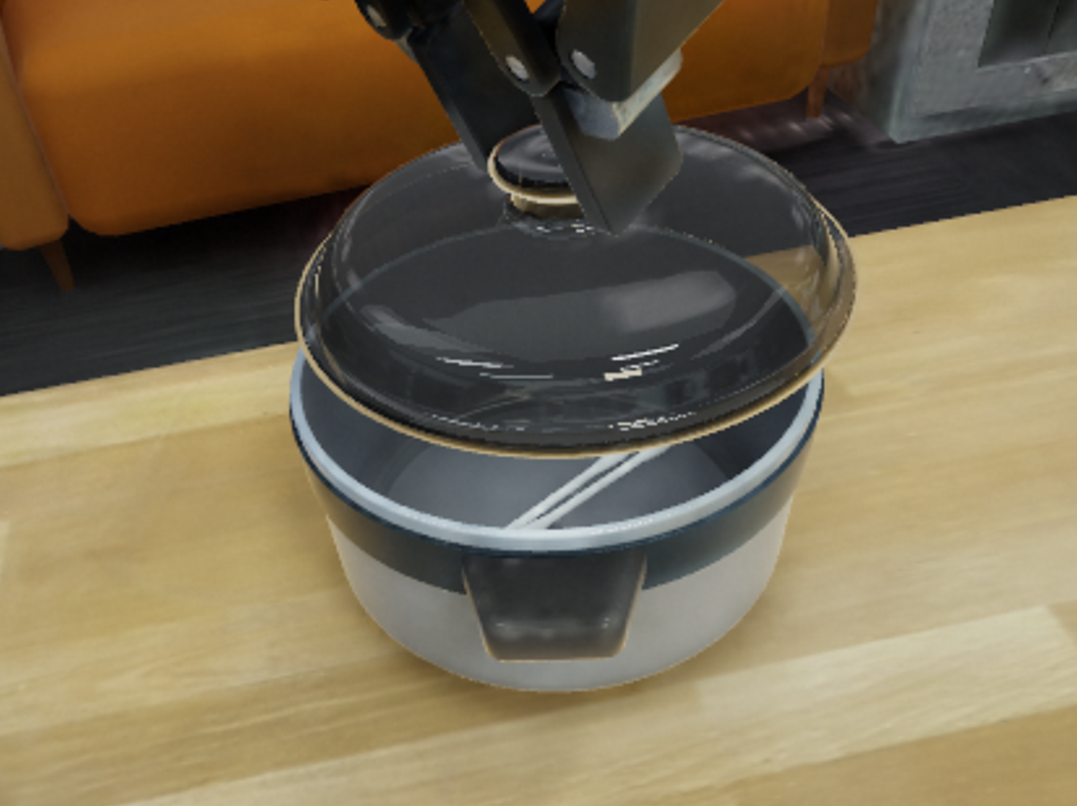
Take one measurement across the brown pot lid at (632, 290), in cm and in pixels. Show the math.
True span ≈ 12.1 cm
Endpoints: (297, 290), (860, 290)
Apparent span = 860 − 297 = 563 px
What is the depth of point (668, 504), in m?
0.277
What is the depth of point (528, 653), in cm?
18.8
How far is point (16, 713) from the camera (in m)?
0.251
